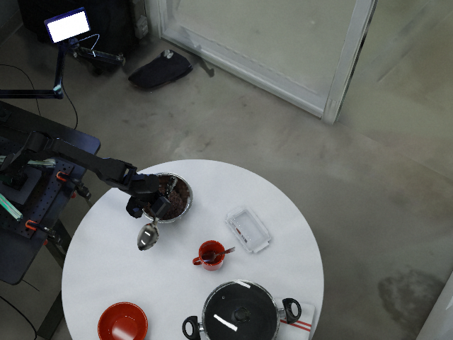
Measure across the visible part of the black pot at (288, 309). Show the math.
Real size: about 8.2 cm
Edge pixels: (289, 298), (289, 324)
Apparent size = 324 - 298 = 26 px
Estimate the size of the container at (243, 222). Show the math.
Real size: about 15.6 cm
Edge pixels: (234, 209), (260, 244)
Apparent size = sqrt((260 - 234)^2 + (244 - 209)^2) = 44 px
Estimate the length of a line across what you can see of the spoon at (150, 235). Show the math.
Real size: about 6.8 cm
Edge pixels: (142, 227), (156, 241)
Apparent size = sqrt((156 - 142)^2 + (241 - 227)^2) = 20 px
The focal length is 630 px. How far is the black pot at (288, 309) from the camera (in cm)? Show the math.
Distance from the camera = focal length * real size / apparent size = 630 * 8.2 / 26 = 198.7 cm
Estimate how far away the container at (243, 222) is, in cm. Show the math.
Distance from the camera = focal length * real size / apparent size = 630 * 15.6 / 44 = 223.4 cm
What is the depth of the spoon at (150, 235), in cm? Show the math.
Distance from the camera = focal length * real size / apparent size = 630 * 6.8 / 20 = 214.2 cm
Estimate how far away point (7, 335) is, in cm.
280.7
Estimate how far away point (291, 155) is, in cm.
326.2
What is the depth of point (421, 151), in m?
3.29
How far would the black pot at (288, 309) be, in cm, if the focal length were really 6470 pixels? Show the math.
Distance from the camera = focal length * real size / apparent size = 6470 * 8.2 / 26 = 2040.5 cm
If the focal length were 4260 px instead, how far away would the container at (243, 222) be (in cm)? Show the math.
Distance from the camera = focal length * real size / apparent size = 4260 * 15.6 / 44 = 1510.4 cm
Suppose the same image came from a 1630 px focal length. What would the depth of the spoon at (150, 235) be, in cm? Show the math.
Distance from the camera = focal length * real size / apparent size = 1630 * 6.8 / 20 = 554.2 cm
